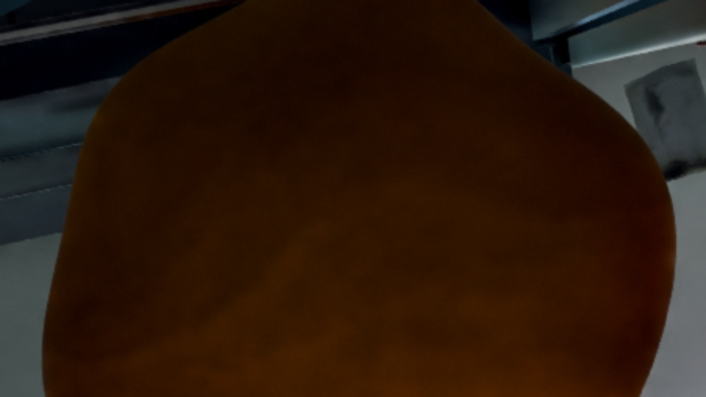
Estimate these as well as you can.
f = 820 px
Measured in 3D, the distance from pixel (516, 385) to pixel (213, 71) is 2.0 in.
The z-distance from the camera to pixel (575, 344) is 3.7 in.
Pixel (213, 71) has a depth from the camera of 3.9 in.
